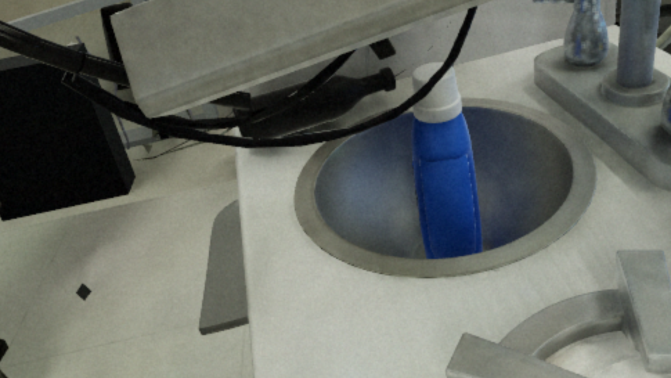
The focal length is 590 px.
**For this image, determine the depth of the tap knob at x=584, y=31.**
Looks like 342 mm.

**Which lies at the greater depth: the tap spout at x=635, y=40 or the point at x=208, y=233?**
The point at x=208, y=233.

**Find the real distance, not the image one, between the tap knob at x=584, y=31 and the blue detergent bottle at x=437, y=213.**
Approximately 155 mm.

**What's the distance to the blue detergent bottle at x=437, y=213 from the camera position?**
Estimated at 294 mm.

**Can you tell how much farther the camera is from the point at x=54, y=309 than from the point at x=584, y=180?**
The point at x=54, y=309 sits 1415 mm further back.

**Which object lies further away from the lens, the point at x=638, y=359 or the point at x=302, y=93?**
That's the point at x=302, y=93.

